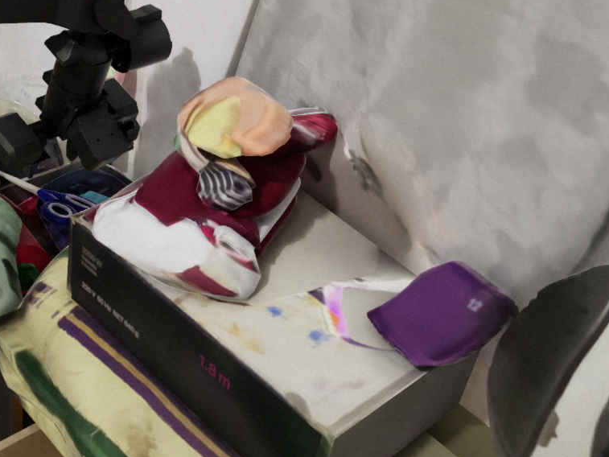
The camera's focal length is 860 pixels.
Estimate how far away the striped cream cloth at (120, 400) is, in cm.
77.6
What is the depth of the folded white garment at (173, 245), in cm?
81.1
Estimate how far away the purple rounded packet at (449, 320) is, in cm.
75.2
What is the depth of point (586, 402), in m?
0.67
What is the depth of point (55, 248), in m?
1.11
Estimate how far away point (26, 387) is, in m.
0.85
